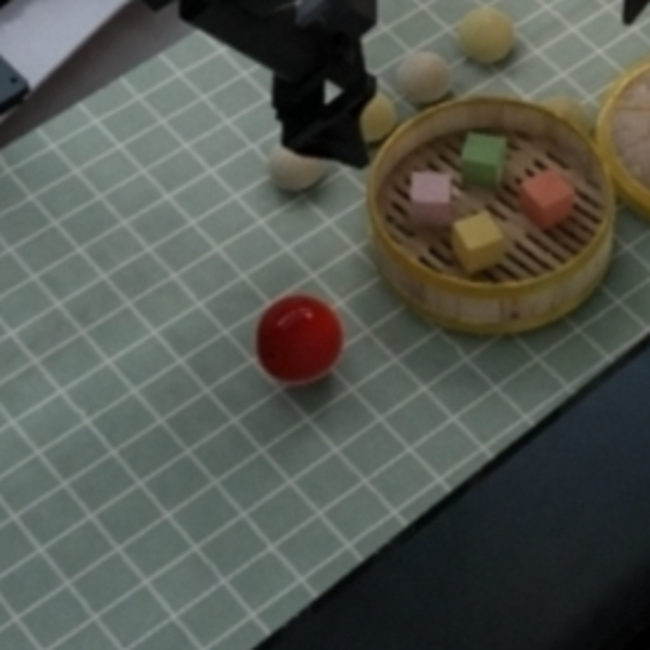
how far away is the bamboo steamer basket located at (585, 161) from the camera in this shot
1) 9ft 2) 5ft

2) 5ft

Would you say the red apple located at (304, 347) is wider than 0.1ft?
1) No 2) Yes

2) Yes

